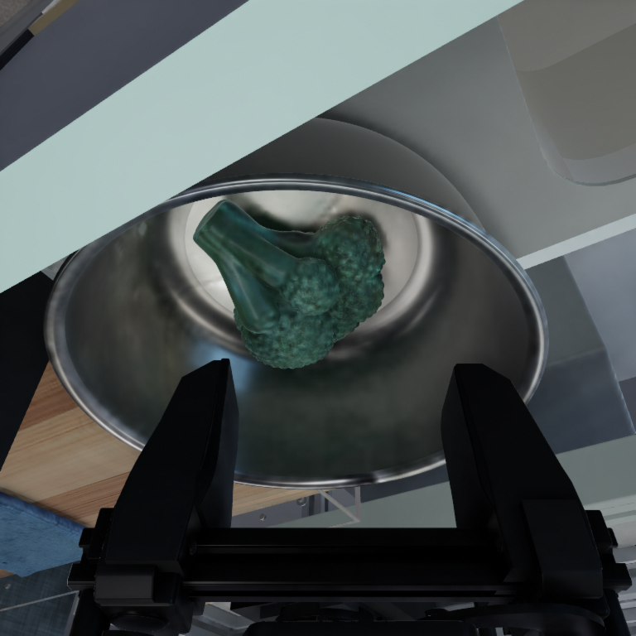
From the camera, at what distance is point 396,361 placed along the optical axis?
0.624ft

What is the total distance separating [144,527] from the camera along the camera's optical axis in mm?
94

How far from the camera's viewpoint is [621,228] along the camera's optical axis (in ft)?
0.937

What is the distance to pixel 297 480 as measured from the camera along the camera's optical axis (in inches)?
7.06

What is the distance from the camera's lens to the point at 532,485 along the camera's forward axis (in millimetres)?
102

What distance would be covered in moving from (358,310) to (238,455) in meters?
0.065

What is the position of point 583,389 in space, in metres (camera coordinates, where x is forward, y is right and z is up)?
(0.557, 0.268, -0.072)

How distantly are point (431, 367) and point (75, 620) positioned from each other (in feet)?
0.397

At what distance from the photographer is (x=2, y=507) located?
335mm

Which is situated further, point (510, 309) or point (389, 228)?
point (389, 228)

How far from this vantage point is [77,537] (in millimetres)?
368

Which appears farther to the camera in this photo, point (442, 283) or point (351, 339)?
point (351, 339)

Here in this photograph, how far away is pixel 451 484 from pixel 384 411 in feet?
0.198

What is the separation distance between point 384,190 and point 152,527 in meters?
0.070

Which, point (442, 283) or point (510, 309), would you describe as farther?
point (442, 283)

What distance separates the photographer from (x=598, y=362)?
20.67 inches

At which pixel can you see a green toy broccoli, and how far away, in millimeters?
[293,305], 142 millimeters

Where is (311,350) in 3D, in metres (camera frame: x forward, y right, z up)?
(0.154, -0.002, -0.009)
